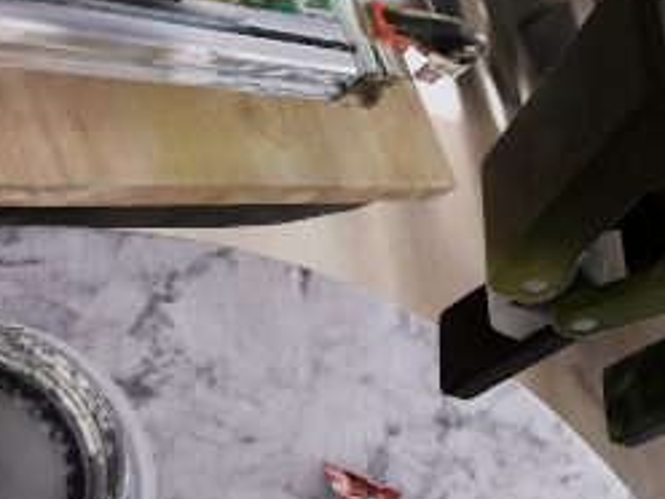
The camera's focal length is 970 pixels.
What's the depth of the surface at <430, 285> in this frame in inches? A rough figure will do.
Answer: 76 in.
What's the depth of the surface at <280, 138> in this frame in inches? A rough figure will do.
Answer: 26 in.
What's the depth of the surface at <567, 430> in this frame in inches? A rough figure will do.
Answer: 31 in.
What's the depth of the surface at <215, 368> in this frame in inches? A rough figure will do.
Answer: 24 in.
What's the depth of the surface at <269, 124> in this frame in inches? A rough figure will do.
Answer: 26 in.
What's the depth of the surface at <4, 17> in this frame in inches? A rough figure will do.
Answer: 20 in.
